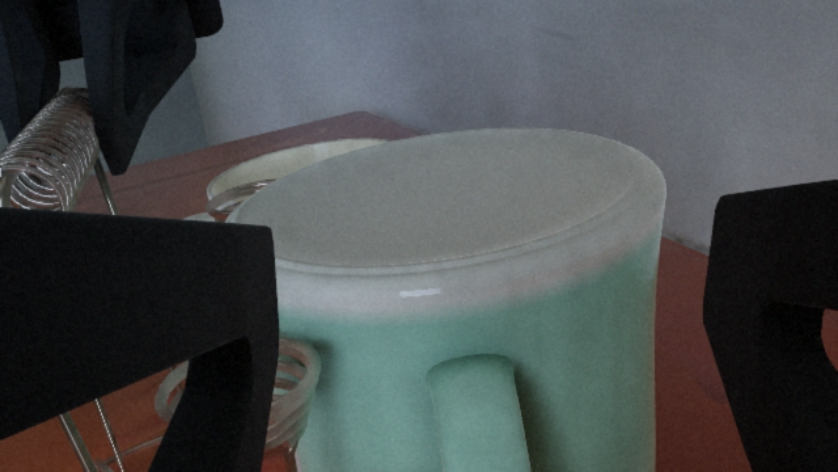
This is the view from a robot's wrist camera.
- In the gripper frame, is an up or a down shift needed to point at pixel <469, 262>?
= down
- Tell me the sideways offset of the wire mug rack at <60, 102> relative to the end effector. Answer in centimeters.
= 9.1 left
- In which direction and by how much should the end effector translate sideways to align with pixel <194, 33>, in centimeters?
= 7.9 left
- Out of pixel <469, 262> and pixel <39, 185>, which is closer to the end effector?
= pixel <469, 262>
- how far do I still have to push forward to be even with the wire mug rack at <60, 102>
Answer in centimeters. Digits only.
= 11.5
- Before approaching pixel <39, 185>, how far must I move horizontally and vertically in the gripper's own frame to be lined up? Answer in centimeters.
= 9.1 left and 2.1 down
